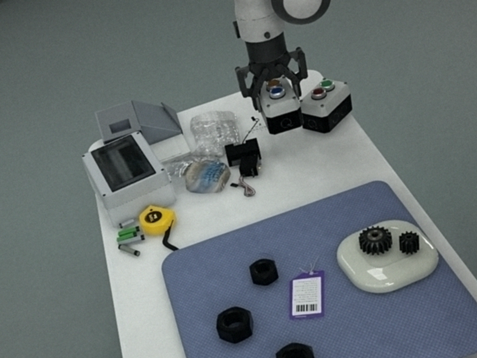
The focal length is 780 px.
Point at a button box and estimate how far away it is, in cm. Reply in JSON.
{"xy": [287, 114], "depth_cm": 153.8}
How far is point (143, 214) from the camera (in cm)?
155.4
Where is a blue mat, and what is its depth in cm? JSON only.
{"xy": [380, 327], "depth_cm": 118.7}
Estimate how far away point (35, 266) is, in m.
2.75
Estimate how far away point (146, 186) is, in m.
1.56
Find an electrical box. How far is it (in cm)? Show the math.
Pixel: (121, 177)
Edges: (95, 193), (161, 163)
Span in the image = sqrt((161 - 95)^2 + (193 - 163)^2) = 72 px
Actual span ≈ 15.2 cm
Distance from the camera = focal length * actual span / span in the image = 780 * 15.2 / 72 = 164.7 cm
